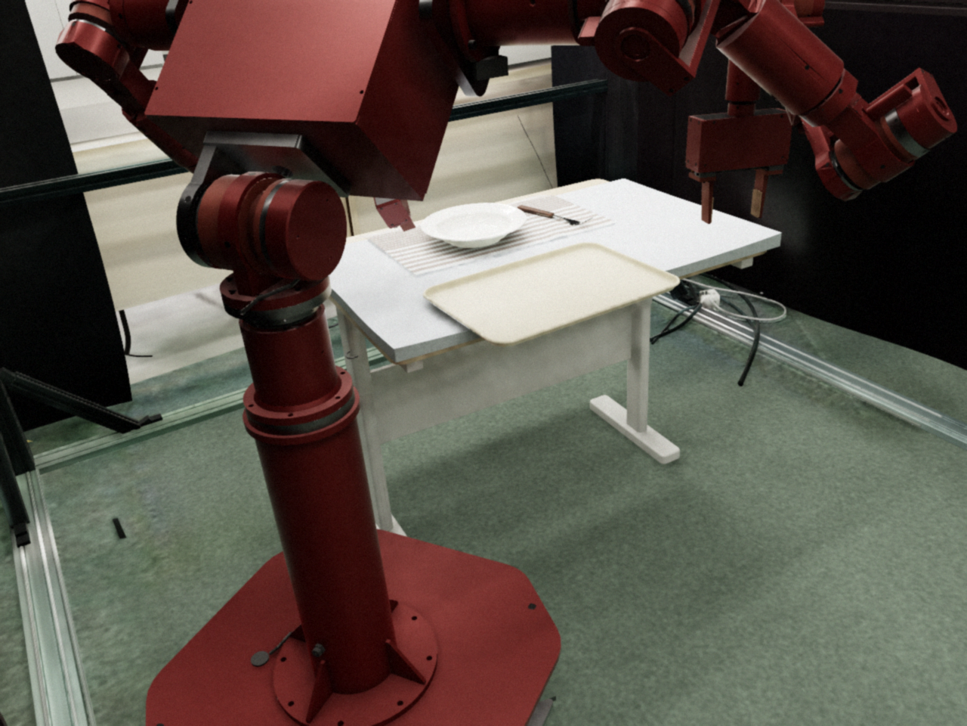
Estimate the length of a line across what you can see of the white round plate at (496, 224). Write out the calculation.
Actual span ≈ 20.7 cm
Edge pixels: (420, 229), (524, 222)
Apparent span = √((524 - 420)² + (229 - 222)²) = 104 px
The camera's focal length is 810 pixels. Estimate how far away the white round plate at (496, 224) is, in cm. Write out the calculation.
Distance from the camera = focal length × actual span / apparent span = 810 × 20.7 / 104 = 161.2 cm
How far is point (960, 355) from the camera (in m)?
2.308
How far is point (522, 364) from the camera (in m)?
1.881
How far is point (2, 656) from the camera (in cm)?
162.8
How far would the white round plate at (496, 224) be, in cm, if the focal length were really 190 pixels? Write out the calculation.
Distance from the camera = focal length × actual span / apparent span = 190 × 20.7 / 104 = 37.8 cm
